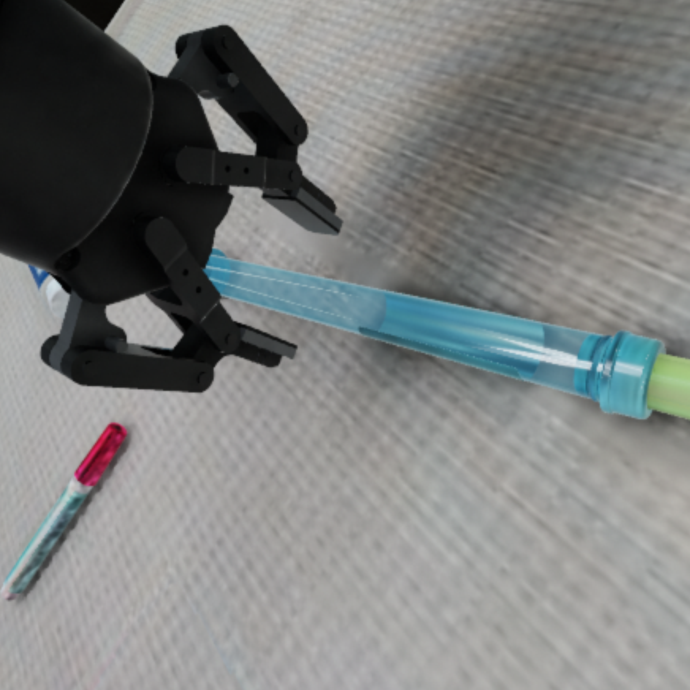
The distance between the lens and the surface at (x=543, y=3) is 0.294m.
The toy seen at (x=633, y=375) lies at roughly 0.201m from the camera.
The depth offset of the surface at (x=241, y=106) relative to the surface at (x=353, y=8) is -0.165m.
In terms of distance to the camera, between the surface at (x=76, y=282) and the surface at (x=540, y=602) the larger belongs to the surface at (x=540, y=602).
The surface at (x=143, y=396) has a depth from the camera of 0.391m.
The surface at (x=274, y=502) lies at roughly 0.306m from the camera.
